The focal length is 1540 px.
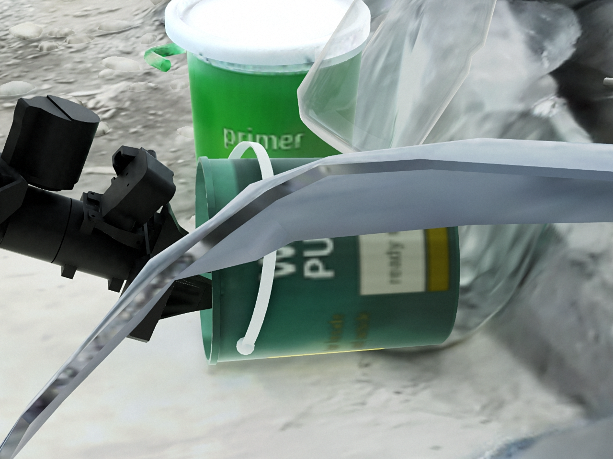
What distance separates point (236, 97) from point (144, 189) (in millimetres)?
348

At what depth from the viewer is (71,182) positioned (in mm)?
1249

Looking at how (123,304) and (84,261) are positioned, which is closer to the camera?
(123,304)

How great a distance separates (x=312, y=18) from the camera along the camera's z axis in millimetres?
1617

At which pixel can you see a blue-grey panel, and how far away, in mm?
[451, 173], 897 mm

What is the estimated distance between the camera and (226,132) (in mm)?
1603

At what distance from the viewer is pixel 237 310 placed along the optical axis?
4.078 feet

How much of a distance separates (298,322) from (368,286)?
6.5 cm

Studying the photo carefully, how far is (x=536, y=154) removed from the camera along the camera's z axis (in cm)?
75.5

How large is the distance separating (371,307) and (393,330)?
3.6 cm

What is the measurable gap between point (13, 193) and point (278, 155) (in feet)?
1.448

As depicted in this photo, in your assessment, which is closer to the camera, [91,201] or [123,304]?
[123,304]

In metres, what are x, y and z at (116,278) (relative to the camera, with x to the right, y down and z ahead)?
(-0.158, 0.041, 1.284)

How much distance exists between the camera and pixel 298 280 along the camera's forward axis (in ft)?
4.080

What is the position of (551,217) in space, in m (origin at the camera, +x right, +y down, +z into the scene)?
(0.162, -0.008, 1.020)

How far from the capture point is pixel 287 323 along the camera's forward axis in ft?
4.129

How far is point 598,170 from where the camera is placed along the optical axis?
0.727 metres

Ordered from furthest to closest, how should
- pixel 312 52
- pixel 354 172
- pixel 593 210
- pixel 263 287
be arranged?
1. pixel 312 52
2. pixel 263 287
3. pixel 593 210
4. pixel 354 172
